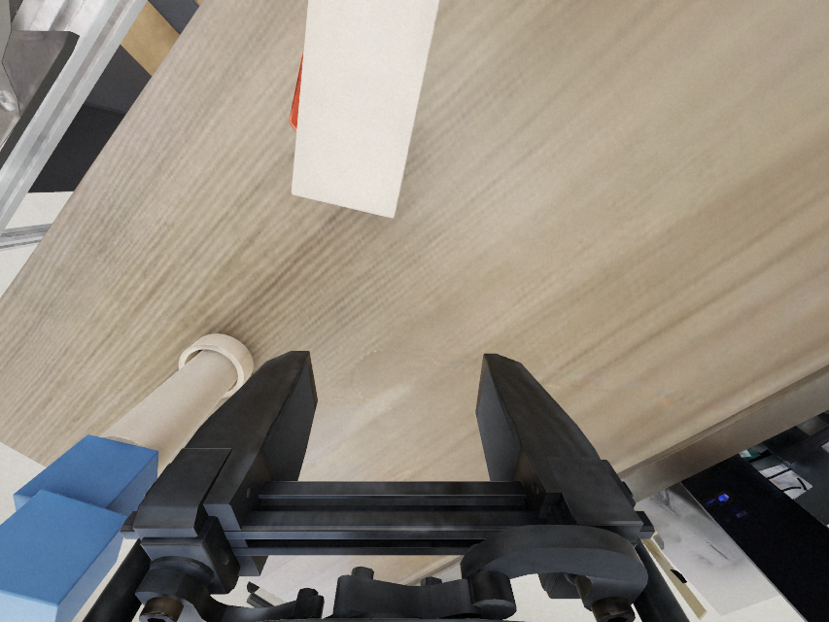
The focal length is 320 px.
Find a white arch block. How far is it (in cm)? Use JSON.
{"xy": [380, 98], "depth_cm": 8.0}
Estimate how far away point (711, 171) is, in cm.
17.8
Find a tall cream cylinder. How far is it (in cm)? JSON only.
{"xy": [209, 374], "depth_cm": 19.0}
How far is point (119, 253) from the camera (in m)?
0.197
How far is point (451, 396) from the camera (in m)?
0.237
